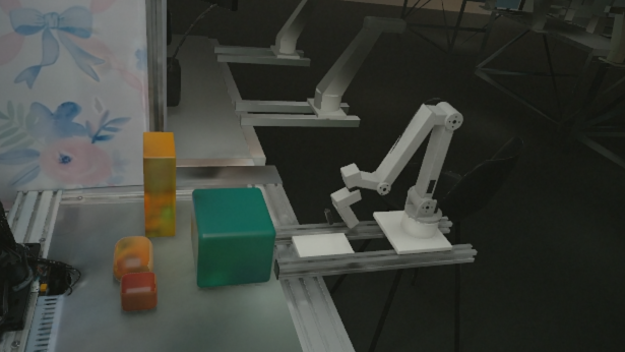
- real distance the teal box seen at (231, 258) to the small red block seen at (133, 288): 17.1 centimetres.
- camera range to the orange carton seen at (160, 141): 98.5 centimetres.
- the orange carton seen at (160, 141) to point (51, 238) dist: 28.6 centimetres.
- point (157, 30) to point (11, 235) dist: 45.6 centimetres.
- point (180, 327) compared to point (323, 247), nearer: Point (180, 327).
- lens-to-small red block seen at (133, 288) distance: 82.7 centimetres.
- 3D dist point (418, 127) to point (323, 247): 31.7 centimetres.
- point (319, 289) vs point (11, 235) farther: Point (319, 289).
